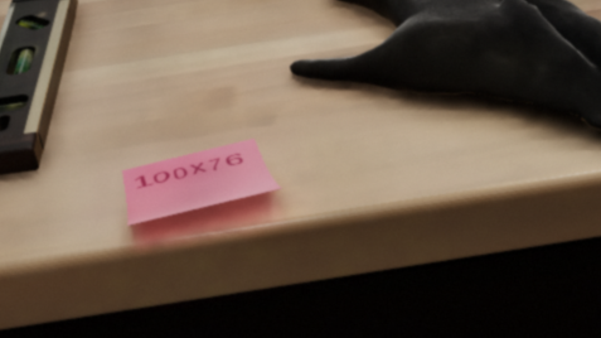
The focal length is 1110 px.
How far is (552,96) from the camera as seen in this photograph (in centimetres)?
57.6

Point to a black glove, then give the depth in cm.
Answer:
[517, 42], 60.8 cm

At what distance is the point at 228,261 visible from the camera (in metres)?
0.549

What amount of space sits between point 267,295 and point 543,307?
0.150m

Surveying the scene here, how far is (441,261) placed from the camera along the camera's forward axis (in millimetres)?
579

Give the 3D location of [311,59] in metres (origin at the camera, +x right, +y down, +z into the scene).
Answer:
(0.007, -0.065, 0.665)

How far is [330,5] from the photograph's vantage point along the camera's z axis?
74.3 centimetres

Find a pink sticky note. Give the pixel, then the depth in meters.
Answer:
(213, 182), 0.577 meters

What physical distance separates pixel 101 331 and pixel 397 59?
220mm

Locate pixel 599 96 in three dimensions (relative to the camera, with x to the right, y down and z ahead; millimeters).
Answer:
(154, -37, 575)

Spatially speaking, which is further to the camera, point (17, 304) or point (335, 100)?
point (335, 100)

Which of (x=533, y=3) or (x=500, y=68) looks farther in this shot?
(x=533, y=3)

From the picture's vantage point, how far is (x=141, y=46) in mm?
725

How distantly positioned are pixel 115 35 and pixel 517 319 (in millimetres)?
328

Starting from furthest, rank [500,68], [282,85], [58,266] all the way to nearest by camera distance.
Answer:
[282,85], [500,68], [58,266]

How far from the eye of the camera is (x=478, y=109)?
611 mm

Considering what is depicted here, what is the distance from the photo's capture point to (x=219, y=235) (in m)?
0.543

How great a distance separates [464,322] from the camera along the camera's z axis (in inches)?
23.52

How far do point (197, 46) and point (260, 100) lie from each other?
90mm
